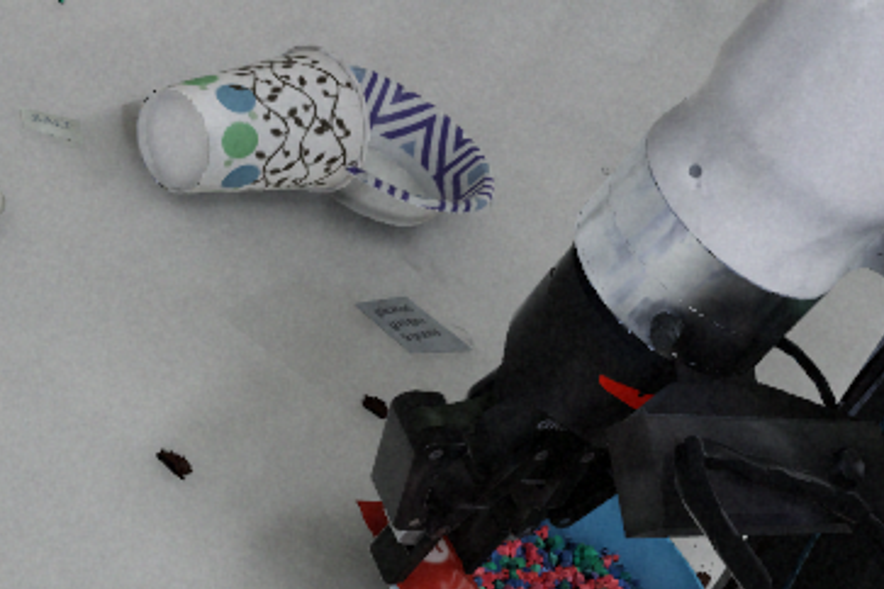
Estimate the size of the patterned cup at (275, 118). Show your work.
Real size ≈ 13.2 cm
Edge pixels: (138, 118), (367, 118)
Apparent size = 367 − 138 = 229 px
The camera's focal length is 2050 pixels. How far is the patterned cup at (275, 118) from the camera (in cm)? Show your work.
Distance from the camera = focal length × real size / apparent size = 2050 × 13.2 / 229 = 118.2 cm
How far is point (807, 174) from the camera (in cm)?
68.4
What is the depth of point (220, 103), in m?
1.144
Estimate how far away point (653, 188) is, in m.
0.716
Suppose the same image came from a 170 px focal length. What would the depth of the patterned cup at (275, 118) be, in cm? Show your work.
Distance from the camera = focal length × real size / apparent size = 170 × 13.2 / 229 = 9.8 cm
